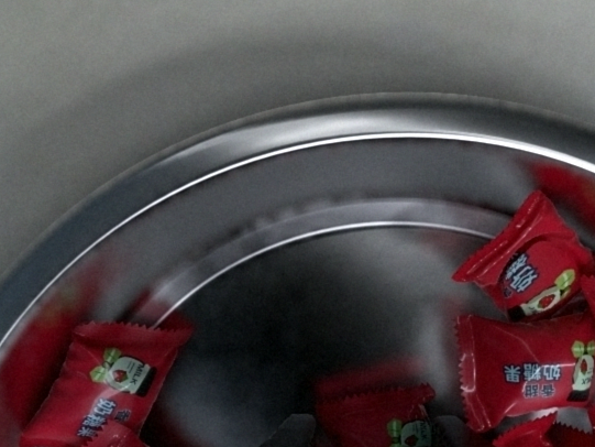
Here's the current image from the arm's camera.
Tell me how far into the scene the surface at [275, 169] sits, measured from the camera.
182 mm
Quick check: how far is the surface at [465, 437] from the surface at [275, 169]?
74 mm
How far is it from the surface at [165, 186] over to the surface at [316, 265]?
53 mm
